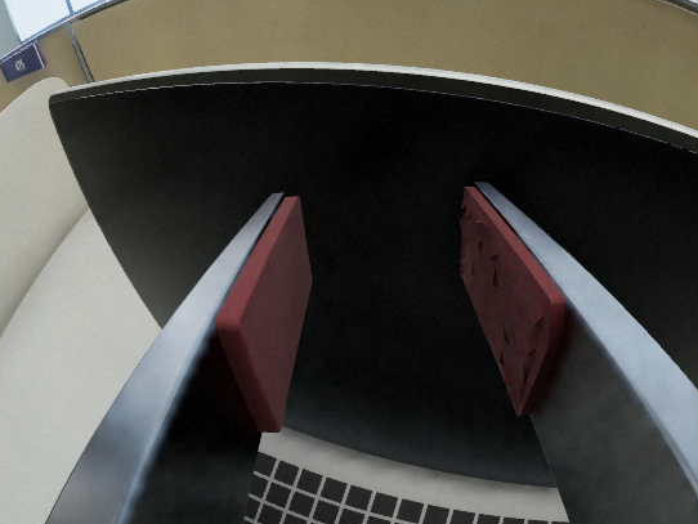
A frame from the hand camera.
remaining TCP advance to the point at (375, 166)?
0.7 centimeters.
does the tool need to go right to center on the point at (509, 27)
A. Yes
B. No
A.
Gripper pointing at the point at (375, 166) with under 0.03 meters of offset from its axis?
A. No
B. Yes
B.
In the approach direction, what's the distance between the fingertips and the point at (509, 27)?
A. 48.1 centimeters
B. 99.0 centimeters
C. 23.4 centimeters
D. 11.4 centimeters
C.
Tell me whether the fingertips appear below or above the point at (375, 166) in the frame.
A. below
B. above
A.
